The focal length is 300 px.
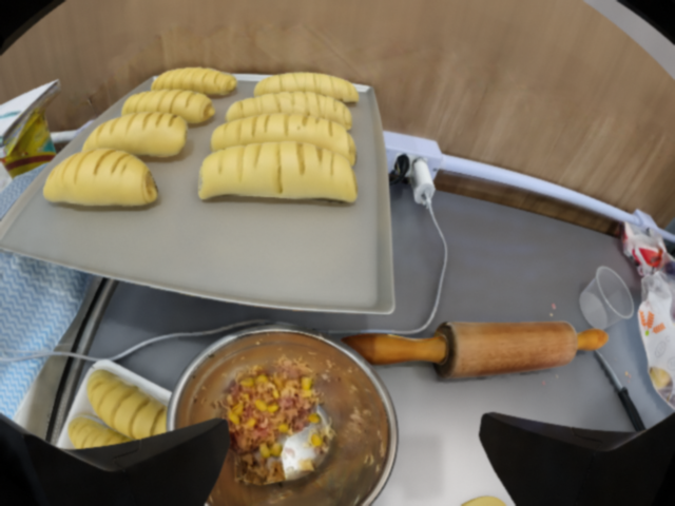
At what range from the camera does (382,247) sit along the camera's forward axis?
20.8 centimetres

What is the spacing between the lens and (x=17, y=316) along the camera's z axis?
184 mm

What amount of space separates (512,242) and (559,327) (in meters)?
0.206

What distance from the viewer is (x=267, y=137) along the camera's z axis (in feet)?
0.809

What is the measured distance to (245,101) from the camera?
292mm

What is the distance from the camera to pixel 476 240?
458 mm

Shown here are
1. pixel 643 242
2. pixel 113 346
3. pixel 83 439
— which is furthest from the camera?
pixel 643 242

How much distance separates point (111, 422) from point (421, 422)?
305mm

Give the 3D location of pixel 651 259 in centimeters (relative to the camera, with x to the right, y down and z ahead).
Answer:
(76.2, 1.7, 45.6)

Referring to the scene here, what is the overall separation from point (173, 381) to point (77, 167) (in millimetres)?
225

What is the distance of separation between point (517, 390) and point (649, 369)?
1.058 ft

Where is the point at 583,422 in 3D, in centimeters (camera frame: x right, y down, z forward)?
(33.6, 23.1, 27.2)

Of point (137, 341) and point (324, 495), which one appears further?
point (137, 341)

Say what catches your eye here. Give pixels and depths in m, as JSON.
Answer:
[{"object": "wooden rolling pin", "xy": [540, 345], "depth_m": 0.280}, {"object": "pastry", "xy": [161, 130], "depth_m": 0.238}]

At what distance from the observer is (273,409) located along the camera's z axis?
0.244 meters

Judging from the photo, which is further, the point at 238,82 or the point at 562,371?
the point at 238,82

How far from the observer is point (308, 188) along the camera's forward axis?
0.716 ft

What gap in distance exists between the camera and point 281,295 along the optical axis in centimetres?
17.9
